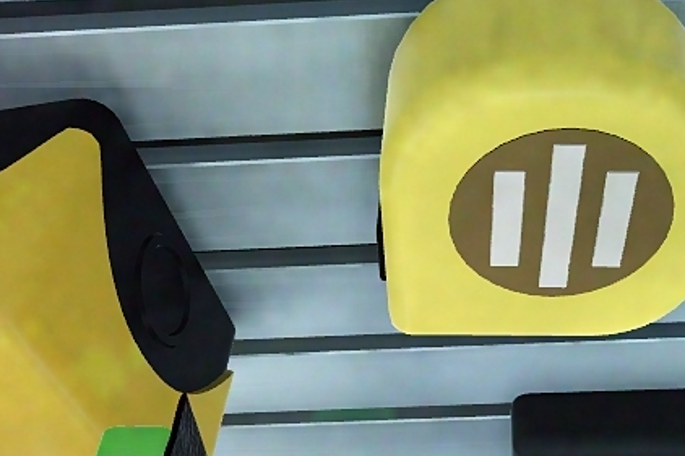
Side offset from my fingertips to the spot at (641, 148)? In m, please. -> right 0.018 m
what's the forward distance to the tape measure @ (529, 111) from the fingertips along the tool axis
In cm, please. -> 3.5 cm
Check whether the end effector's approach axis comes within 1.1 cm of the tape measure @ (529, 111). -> no
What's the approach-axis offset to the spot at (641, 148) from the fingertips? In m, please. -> 0.035 m
